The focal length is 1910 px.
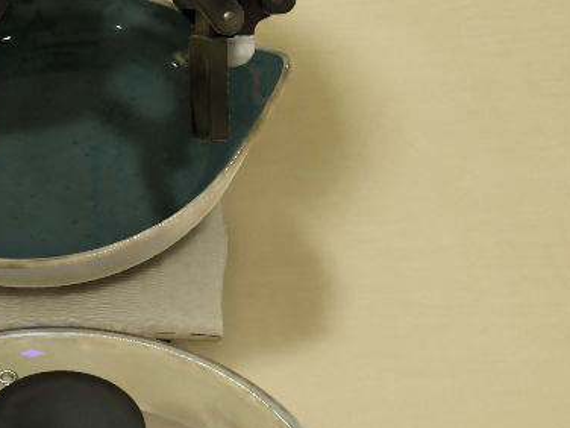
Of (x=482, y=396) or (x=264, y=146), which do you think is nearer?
(x=482, y=396)

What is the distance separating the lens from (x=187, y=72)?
33.87 inches

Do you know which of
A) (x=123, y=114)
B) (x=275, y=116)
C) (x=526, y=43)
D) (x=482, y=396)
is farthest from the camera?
(x=526, y=43)

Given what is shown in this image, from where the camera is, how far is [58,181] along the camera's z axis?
818 millimetres

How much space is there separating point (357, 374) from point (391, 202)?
0.117m

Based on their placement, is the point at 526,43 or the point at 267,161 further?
the point at 526,43

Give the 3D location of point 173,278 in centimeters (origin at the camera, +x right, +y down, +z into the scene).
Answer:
(-4.7, 2.7, 79.8)

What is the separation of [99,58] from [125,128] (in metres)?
0.053

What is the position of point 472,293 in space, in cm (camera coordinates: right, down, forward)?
(8.1, 3.4, 82.9)

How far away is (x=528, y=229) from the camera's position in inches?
34.15

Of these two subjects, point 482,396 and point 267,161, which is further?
point 267,161

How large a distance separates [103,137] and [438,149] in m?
0.168

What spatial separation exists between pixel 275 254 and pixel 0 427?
23.9cm

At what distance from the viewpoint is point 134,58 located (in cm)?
87.5

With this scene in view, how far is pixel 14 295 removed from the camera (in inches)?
30.81

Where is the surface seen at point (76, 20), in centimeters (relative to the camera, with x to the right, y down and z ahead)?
(-9.7, -9.0, 88.3)

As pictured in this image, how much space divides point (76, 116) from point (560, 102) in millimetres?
250

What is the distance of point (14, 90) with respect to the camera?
34.10 inches

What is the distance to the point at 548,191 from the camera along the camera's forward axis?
891 millimetres

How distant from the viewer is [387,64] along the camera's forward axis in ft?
3.155

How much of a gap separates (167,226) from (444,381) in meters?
0.131

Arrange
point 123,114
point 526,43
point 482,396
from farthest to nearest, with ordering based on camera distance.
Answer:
point 526,43
point 123,114
point 482,396

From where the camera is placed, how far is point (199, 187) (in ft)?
2.646
